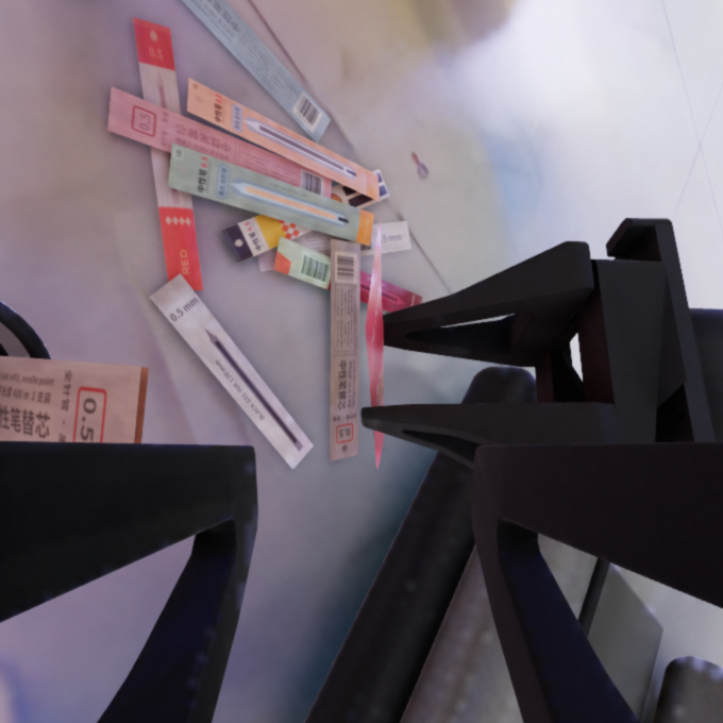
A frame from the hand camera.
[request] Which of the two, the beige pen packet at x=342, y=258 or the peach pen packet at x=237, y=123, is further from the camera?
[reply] the beige pen packet
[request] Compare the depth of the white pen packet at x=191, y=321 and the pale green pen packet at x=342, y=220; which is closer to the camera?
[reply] the white pen packet
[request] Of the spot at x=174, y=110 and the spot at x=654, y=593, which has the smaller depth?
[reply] the spot at x=174, y=110
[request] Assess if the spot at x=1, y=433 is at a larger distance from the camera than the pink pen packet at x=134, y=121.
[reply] nope
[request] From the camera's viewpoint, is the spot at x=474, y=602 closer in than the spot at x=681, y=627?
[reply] yep
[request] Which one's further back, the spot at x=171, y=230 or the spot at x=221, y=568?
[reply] the spot at x=171, y=230
